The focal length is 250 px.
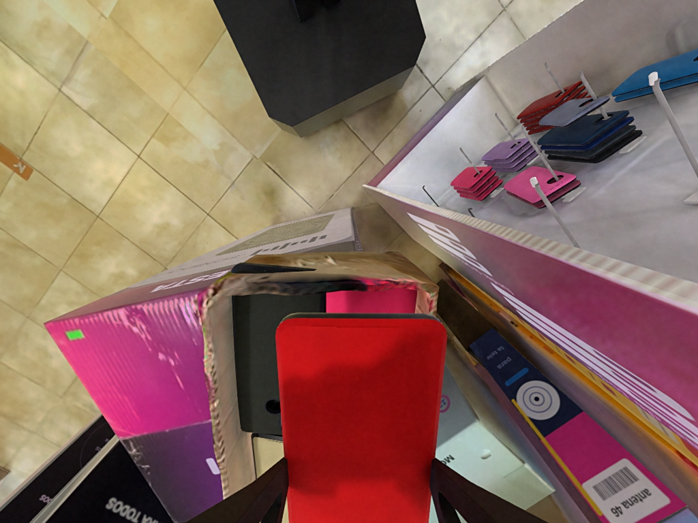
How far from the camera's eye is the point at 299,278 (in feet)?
0.578

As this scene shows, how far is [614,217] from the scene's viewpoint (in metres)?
0.363

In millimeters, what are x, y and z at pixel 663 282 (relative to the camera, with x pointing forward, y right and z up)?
(113, 144, -10)

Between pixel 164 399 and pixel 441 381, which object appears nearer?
pixel 441 381

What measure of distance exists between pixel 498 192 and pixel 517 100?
0.452m

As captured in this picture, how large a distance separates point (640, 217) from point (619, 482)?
46.4cm

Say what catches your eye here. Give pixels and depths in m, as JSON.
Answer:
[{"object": "hanging purple cases", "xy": [505, 148], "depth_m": 0.705}, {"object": "red phone case", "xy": [339, 421], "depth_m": 0.116}]

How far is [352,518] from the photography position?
0.423 feet

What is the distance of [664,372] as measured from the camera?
0.560 ft

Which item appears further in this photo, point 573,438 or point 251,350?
point 573,438

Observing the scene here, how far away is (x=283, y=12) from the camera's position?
0.809 meters

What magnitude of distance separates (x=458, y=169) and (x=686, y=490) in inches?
38.84

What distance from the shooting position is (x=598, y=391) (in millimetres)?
543

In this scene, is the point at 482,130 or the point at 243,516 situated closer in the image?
the point at 243,516

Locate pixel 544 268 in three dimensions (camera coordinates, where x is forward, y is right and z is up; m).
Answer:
(0.194, 0.153, -0.006)

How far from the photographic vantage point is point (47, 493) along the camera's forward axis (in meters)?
1.008

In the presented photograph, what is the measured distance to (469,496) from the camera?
89mm

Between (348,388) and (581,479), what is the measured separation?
2.200ft
